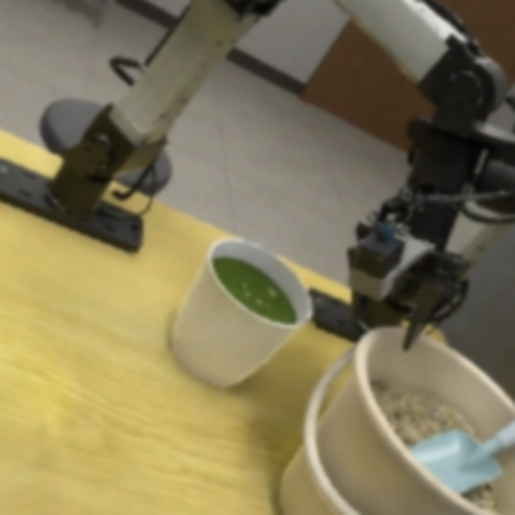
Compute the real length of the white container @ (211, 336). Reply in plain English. 16.1 centimetres end to end.
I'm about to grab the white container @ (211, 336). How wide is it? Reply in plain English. About 11.4 centimetres.
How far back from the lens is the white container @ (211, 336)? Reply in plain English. I'd say 83.0 centimetres.
